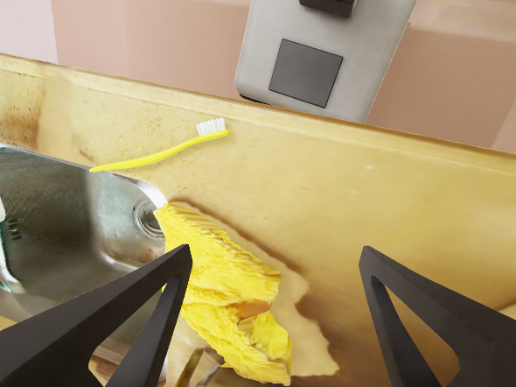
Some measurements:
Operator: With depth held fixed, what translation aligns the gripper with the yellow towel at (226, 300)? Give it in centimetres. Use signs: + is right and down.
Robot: (-5.6, +13.1)
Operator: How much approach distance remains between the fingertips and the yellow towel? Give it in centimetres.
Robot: 6.9
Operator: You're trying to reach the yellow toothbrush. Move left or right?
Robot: left
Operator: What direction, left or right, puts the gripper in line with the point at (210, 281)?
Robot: left
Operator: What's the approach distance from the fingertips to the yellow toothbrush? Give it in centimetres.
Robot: 12.3
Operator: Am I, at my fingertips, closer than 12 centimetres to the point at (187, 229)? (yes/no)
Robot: No
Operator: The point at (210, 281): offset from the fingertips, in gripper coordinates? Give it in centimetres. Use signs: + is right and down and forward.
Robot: (-7.3, +11.2, +7.9)
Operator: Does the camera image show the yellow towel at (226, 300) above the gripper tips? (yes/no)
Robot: No
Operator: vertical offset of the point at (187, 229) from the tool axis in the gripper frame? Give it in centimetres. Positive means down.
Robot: +6.1
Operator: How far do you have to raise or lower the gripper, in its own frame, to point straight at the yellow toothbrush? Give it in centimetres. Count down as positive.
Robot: -3.5
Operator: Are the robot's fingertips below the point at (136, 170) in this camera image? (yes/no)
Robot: Yes
